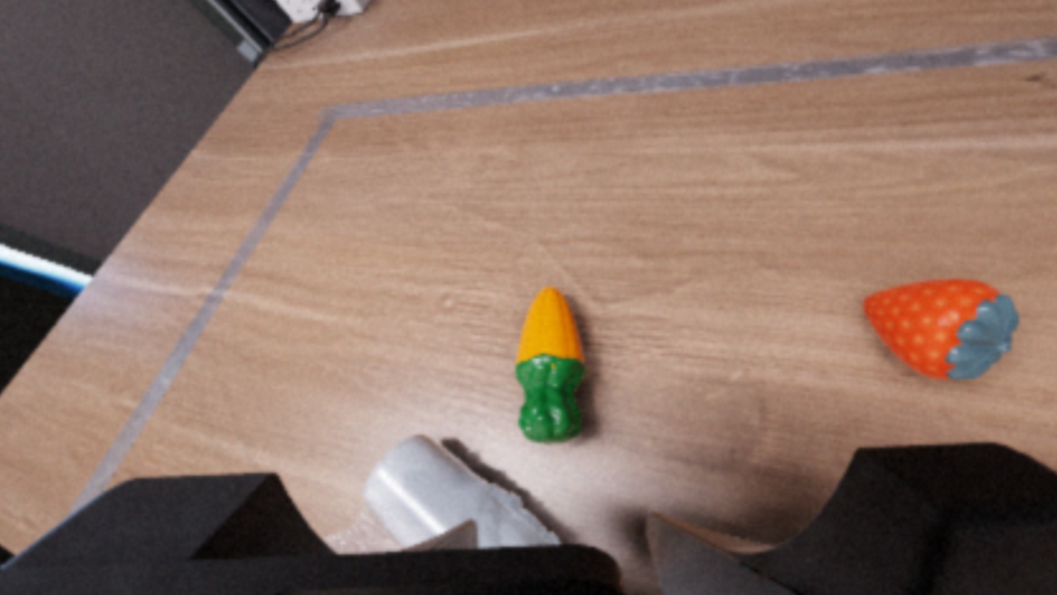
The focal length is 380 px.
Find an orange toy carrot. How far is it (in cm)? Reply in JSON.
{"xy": [545, 329], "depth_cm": 21.0}
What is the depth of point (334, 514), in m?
0.231
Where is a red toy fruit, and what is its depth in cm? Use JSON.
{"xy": [926, 334], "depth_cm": 16.1}
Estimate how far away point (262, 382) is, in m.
0.290
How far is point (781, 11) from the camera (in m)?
0.322
